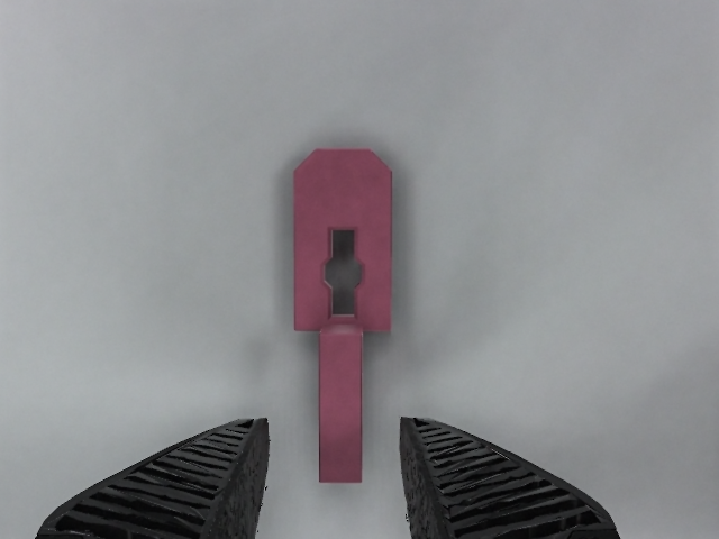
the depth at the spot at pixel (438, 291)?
7.0 inches
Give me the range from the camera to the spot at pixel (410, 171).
7.0 inches
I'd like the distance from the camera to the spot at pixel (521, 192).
7.0 inches
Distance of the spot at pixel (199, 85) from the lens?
7.0 inches
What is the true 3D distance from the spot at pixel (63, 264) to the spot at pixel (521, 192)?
4.3 inches
